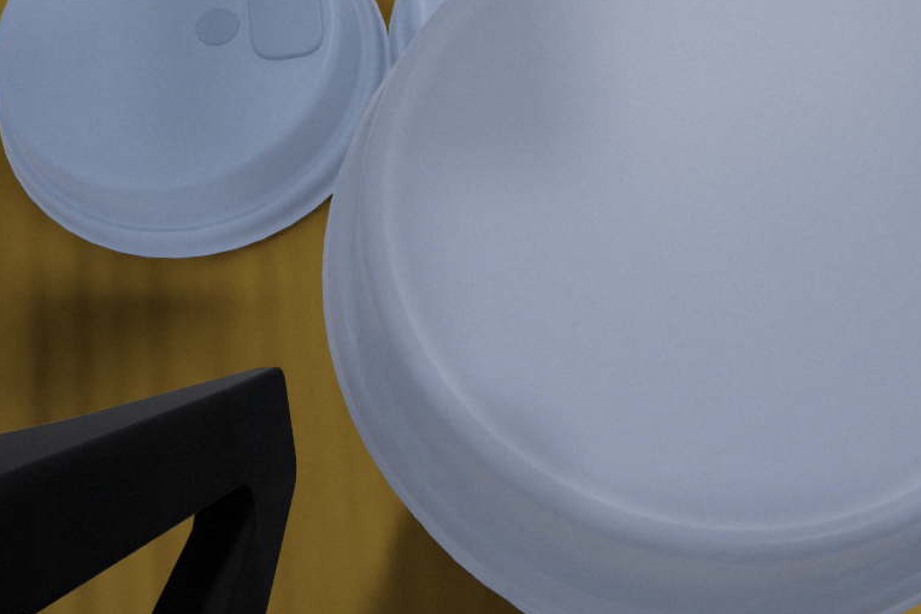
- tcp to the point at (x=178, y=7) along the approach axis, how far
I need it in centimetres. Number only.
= 12.1
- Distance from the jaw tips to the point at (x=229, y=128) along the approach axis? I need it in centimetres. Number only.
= 10.2
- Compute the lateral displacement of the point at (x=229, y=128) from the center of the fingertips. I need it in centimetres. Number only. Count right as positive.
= -8.2
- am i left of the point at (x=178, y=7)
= no
